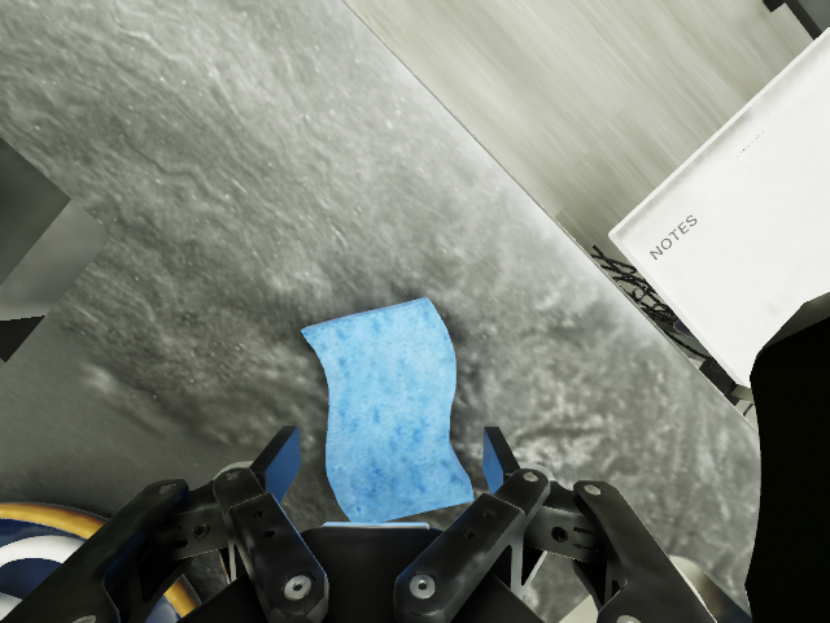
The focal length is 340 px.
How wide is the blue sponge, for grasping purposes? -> 0.067 meters.
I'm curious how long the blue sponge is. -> 0.114 meters.
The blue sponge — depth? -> 0.177 meters.
